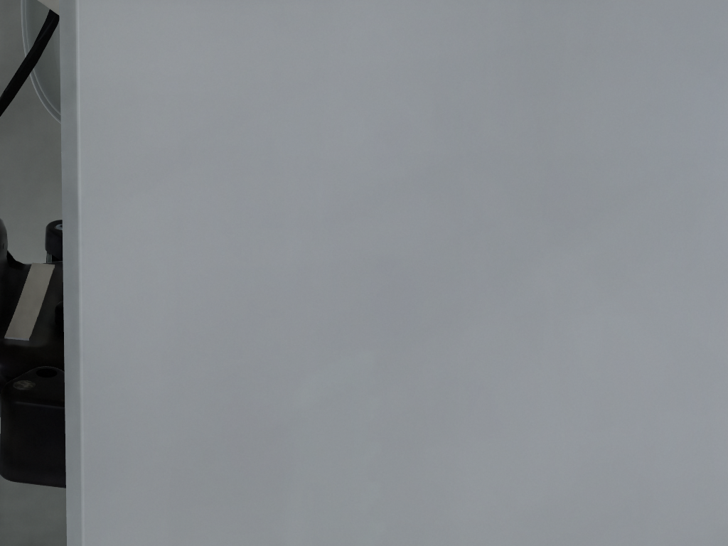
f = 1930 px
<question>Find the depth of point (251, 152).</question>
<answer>18.0 in</answer>
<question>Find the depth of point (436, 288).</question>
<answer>19.5 in</answer>
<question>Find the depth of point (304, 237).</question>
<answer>18.6 in</answer>
